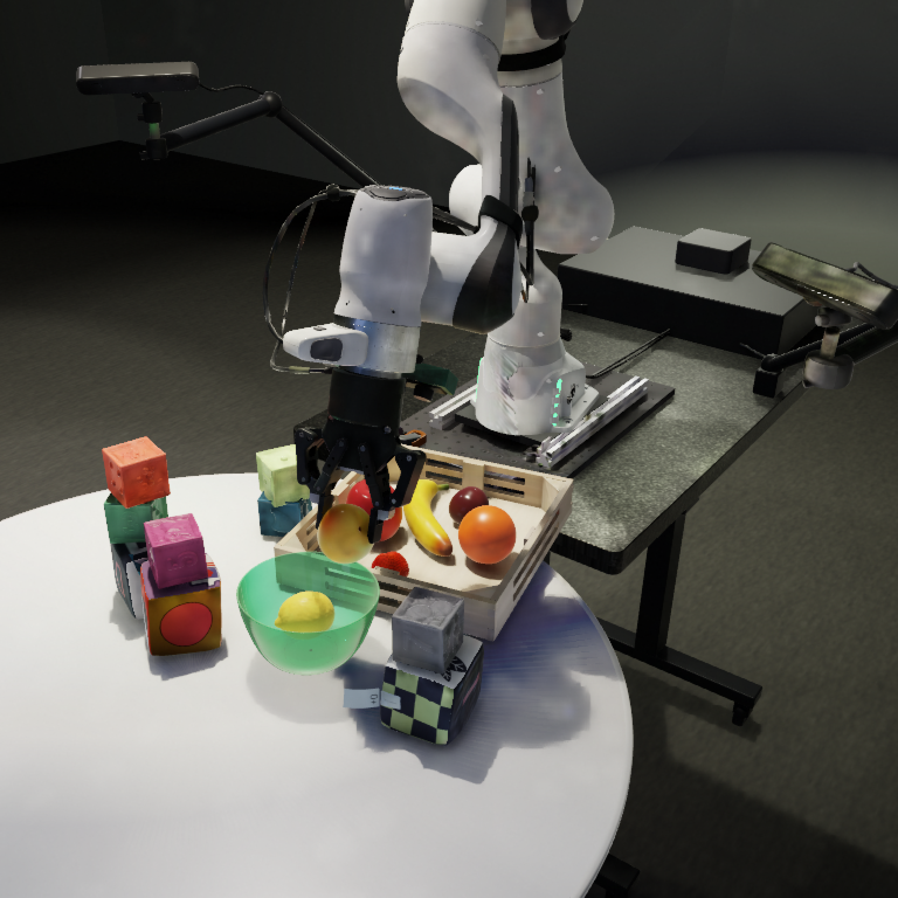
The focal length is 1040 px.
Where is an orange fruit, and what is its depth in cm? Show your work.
Position in the image: (495, 544)
Opposite edges: (458, 534), (516, 534)
Apparent size = 516 - 458 = 58 px
Real size ~ 7.1 cm
Depth = focal length * real size / apparent size = 1040 * 7.1 / 58 = 127.3 cm
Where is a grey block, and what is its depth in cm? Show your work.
Position in the image: (425, 636)
Opposite edges: (417, 667), (437, 591)
Apparent size = sqrt((437 - 417)**2 + (667 - 591)**2) = 79 px
Real size ~ 7.5 cm
Depth = focal length * real size / apparent size = 1040 * 7.5 / 79 = 98.7 cm
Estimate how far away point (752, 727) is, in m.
2.555
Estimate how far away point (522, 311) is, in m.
1.514
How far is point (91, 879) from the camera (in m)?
0.872
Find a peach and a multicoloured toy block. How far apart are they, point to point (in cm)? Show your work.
Peach: at (336, 532), depth ~ 104.3 cm
Multicoloured toy block: at (171, 629), depth ~ 111.1 cm
Difference in the image plane ~ 21.4 cm
Depth difference = 111.1 - 104.3 = 6.8 cm
Distance = sqrt(difference in the image plane**2 + depth difference**2) = sqrt(21.4**2 + 6.8**2) = 22.5 cm
